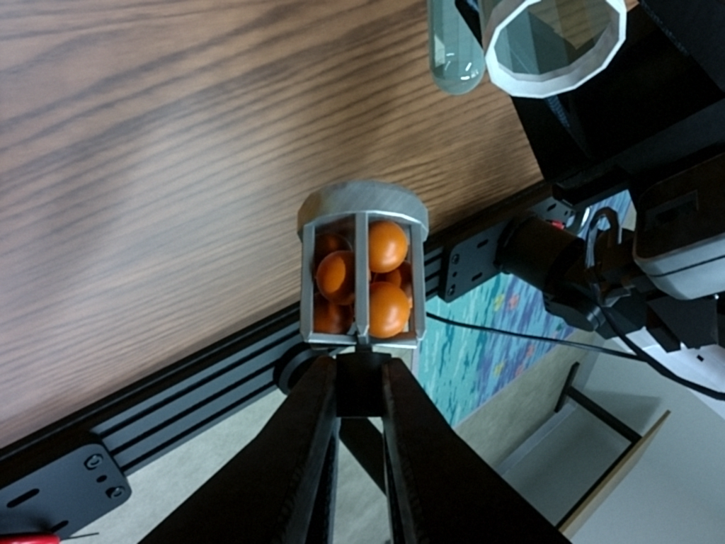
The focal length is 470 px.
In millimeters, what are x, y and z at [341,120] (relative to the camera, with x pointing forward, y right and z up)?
(311, -14, 101)

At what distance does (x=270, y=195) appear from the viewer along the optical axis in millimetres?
305

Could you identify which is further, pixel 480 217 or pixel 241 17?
pixel 480 217

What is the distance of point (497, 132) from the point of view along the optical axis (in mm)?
425

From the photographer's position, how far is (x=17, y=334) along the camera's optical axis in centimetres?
24.9

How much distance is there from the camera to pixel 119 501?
12.29 inches

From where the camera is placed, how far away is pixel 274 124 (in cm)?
28.2

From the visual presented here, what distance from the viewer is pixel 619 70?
19.9 cm

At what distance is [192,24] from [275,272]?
0.167 metres

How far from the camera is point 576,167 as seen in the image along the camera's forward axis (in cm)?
18.9

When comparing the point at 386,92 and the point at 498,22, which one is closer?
the point at 498,22

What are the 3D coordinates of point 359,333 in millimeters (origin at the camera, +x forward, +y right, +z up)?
(89, -1, -12)

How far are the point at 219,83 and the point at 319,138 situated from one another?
0.076m

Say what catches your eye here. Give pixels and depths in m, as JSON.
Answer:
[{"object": "bead basket", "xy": [360, 278], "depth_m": 0.092}]

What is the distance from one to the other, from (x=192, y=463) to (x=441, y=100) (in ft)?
4.987

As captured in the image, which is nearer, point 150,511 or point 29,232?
point 29,232

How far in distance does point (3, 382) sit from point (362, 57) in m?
0.280

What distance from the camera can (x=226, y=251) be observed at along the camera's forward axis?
0.305 metres
